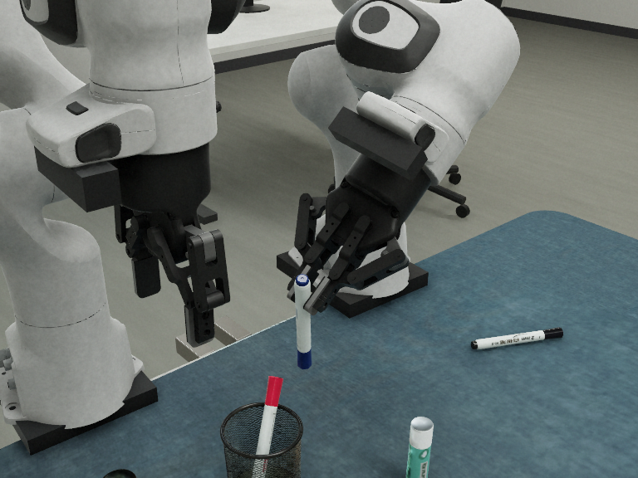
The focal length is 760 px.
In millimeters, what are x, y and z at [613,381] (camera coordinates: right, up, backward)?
(410, -198, -1051)

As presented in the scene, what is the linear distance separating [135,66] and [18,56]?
390mm

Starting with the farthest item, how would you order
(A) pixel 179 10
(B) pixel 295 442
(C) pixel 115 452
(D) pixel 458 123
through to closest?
(C) pixel 115 452
(B) pixel 295 442
(D) pixel 458 123
(A) pixel 179 10

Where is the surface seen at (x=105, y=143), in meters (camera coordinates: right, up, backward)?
(-0.142, 0.064, -0.505)

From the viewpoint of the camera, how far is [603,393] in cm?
102.7

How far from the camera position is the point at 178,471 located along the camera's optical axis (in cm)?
89.6

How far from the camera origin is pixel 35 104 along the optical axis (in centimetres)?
82.7

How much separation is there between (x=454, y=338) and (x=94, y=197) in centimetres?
75.5

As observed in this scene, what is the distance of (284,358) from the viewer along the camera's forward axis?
43.24 inches

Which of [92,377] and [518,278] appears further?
[518,278]

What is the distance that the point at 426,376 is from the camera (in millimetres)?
1061

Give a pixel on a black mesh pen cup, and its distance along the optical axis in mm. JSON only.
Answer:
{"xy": [292, 446], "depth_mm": 796}

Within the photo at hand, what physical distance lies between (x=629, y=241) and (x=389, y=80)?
864 mm

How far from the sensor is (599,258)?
1369mm

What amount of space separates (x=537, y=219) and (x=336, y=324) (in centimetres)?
55.9

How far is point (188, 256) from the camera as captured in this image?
21.70 inches

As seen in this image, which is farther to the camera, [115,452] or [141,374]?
[141,374]

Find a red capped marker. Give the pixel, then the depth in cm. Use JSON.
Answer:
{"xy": [267, 434], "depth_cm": 83.8}

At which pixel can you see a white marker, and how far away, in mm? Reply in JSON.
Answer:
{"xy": [304, 340], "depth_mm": 773}

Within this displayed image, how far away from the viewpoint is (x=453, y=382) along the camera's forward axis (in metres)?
1.049
